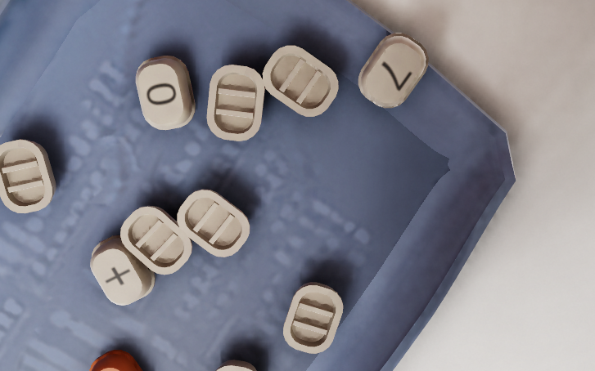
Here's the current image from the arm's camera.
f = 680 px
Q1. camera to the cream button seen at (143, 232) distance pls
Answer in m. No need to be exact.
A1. about 0.11 meters

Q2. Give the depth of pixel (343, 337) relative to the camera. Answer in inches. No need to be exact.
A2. about 5 inches

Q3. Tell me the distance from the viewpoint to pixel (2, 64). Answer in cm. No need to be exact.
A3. about 11 centimeters

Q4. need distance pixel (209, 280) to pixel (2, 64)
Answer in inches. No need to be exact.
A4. about 2 inches

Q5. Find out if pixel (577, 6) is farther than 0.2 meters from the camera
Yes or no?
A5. no

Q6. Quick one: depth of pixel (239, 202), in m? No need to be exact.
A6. about 0.11 meters

